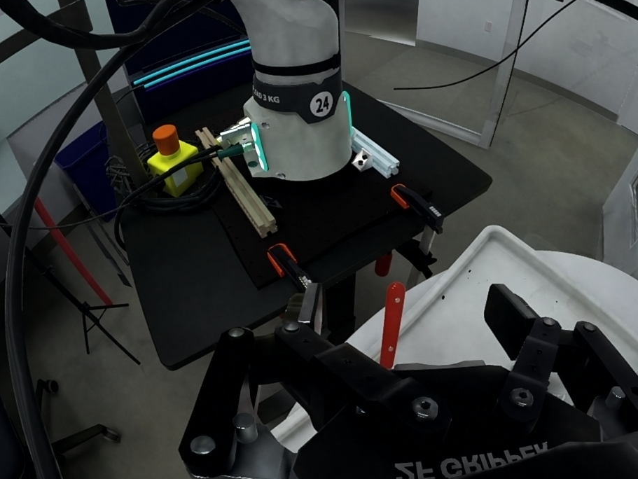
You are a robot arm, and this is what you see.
camera depth of pixel <48, 286> = 1.353 m
closest to lens, pixel <412, 315> or pixel <508, 245> = pixel <412, 315>
measured depth of pixel <16, 410> = 0.914 m
pixel <391, 304> camera range = 0.288 m
estimated depth of pixel <12, 240> = 0.063 m
pixel <302, 132> camera depth = 0.406 m
real distance pixel <302, 132> to pixel <16, 410> = 1.759 m
line length pixel <48, 286> to pixel <12, 240> = 1.917 m
